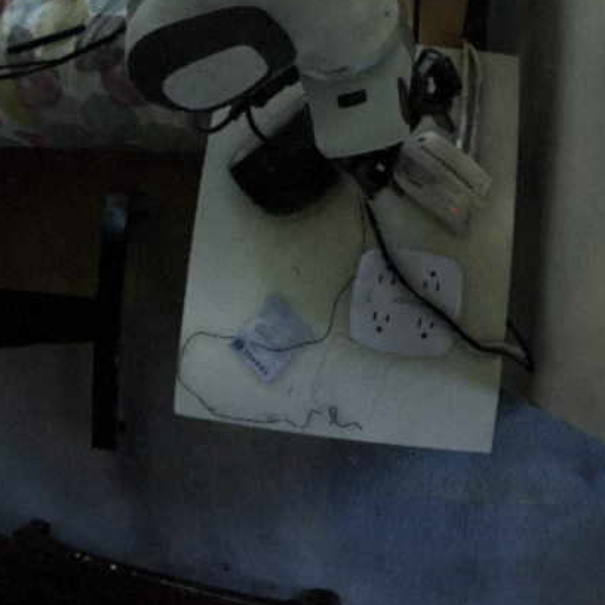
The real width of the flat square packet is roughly 0.07 m.
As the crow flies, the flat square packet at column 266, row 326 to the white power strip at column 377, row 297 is 0.13 m.
